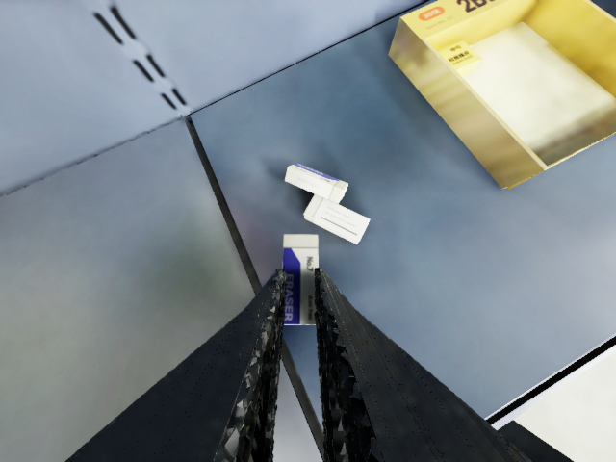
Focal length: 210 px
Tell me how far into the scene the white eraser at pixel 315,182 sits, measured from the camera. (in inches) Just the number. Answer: 5.4
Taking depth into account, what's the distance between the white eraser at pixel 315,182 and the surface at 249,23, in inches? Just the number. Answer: 5.2
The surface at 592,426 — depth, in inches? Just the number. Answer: 30.7
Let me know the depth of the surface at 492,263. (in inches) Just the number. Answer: 5.3
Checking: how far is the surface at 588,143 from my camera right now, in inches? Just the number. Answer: 5.9
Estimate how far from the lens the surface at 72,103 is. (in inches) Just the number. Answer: 5.7
